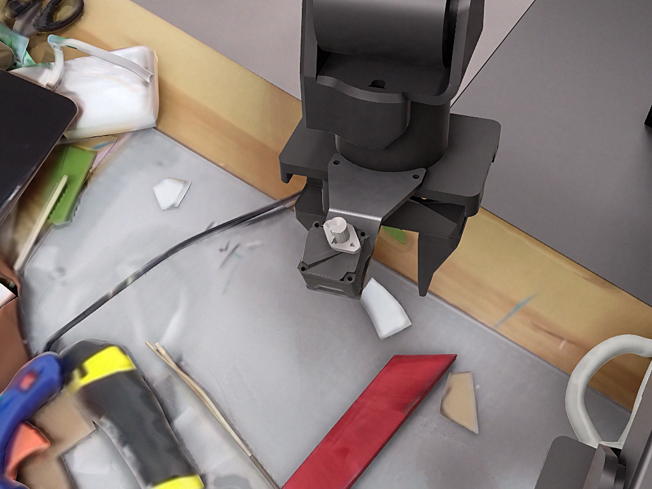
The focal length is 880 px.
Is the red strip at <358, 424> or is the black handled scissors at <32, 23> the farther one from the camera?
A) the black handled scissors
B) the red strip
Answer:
A
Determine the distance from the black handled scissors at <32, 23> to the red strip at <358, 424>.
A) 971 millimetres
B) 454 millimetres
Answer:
B
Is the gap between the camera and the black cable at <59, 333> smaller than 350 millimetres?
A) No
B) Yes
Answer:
A
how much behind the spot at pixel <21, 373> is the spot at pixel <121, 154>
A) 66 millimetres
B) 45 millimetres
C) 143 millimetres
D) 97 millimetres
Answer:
D
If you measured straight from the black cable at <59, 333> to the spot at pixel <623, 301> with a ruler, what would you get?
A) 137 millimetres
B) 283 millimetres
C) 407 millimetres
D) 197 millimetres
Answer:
C
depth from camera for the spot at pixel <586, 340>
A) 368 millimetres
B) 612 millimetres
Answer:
B
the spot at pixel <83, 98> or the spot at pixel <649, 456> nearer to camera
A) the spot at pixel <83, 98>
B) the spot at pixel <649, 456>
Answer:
B
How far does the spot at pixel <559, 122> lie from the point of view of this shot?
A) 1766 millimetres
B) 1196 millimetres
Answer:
B
